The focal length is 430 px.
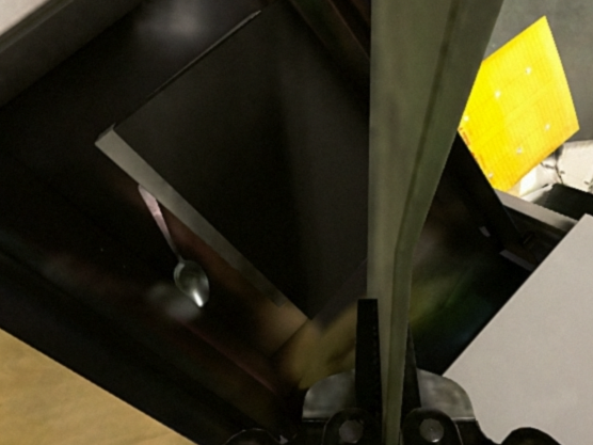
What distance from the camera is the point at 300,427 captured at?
105 mm

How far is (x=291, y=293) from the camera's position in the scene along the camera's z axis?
50.1 cm

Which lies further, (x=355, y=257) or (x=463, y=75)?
(x=355, y=257)

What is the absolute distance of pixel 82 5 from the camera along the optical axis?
0.252 m

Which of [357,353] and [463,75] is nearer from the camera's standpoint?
[463,75]

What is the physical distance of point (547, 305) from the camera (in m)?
0.315

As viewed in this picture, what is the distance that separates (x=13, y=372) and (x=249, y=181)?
1.278 ft

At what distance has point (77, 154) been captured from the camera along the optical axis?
48.0 centimetres

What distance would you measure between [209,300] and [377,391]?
49.6 centimetres

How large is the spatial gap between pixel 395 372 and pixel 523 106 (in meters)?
0.760

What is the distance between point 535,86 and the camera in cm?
69.1

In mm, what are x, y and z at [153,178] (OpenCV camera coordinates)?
(-141, -48, 466)

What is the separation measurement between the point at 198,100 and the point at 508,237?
34.4cm

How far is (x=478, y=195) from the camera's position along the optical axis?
1.386 feet

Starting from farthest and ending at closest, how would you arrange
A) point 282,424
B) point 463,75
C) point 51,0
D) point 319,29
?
point 282,424, point 319,29, point 51,0, point 463,75

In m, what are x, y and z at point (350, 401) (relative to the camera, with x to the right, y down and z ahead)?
(0.014, 0.041, 0.109)

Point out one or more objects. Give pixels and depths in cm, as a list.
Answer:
- spoon (192, 283): 56.7 cm

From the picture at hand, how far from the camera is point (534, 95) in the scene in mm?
696
